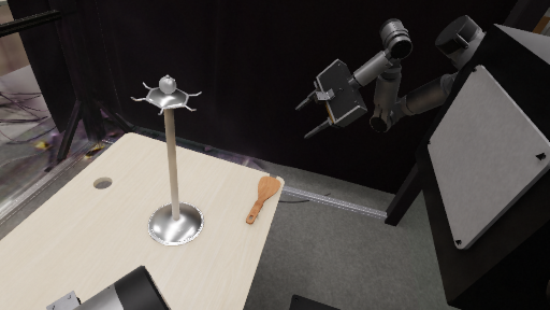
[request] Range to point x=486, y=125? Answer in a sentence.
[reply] In this image, the depth of point x=486, y=125 is roughly 339mm.
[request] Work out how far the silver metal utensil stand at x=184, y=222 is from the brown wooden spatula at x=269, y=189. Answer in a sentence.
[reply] Going straight from the silver metal utensil stand at x=184, y=222 to the brown wooden spatula at x=269, y=189 covers 291mm.
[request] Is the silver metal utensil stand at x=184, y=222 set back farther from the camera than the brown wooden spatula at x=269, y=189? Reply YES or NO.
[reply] NO
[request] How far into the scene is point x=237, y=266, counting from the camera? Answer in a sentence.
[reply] The depth of point x=237, y=266 is 758mm.
